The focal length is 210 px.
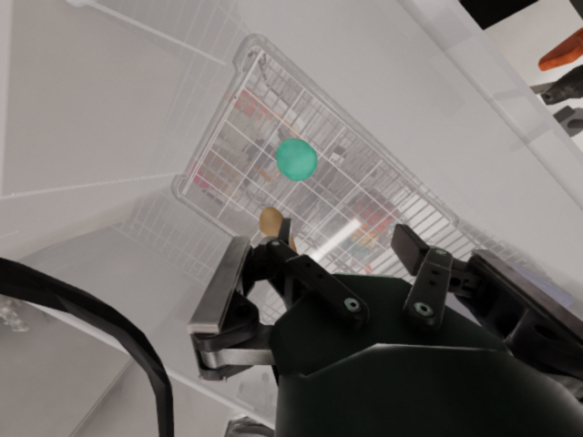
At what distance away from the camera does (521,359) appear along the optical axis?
0.235 feet

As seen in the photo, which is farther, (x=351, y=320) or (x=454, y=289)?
(x=454, y=289)

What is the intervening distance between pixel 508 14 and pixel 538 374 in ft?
2.083

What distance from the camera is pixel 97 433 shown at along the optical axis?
638 mm

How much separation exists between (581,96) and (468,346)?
45.4cm

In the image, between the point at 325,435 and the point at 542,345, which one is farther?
the point at 542,345

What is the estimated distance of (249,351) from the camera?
7.3 centimetres

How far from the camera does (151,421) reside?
0.725 m

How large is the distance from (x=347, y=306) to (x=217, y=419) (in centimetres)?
114.8

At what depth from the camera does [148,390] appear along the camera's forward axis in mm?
772

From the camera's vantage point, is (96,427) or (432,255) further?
(96,427)

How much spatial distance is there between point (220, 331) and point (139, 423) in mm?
1046

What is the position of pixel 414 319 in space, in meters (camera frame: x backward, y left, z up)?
(-0.072, -0.043, -0.035)

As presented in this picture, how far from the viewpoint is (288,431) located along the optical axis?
46mm

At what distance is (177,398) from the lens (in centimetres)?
80.8

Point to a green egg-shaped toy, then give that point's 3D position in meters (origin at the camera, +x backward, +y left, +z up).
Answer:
(295,157), at (-0.301, -0.006, 0.089)

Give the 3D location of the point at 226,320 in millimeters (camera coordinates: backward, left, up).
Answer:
(-72, 23, -36)

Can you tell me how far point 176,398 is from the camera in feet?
2.644
